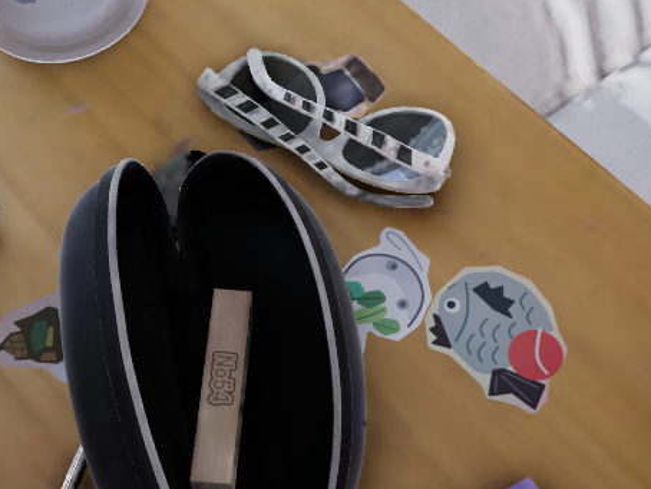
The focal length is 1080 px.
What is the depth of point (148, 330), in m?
0.428
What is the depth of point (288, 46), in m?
0.506
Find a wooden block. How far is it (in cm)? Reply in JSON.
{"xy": [205, 475], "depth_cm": 37.9}
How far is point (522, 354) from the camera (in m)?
0.433
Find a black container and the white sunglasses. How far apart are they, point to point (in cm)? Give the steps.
Black container: pixel (309, 362), depth ≈ 41.7 cm
White sunglasses: pixel (410, 138), depth ≈ 46.5 cm
Offset across the image ≈ 10.0 cm
Depth offset = 46.5 - 41.7 = 4.8 cm
Distance = √(offset across the image² + depth offset²) = √(10.0² + 4.8²) = 11.1 cm
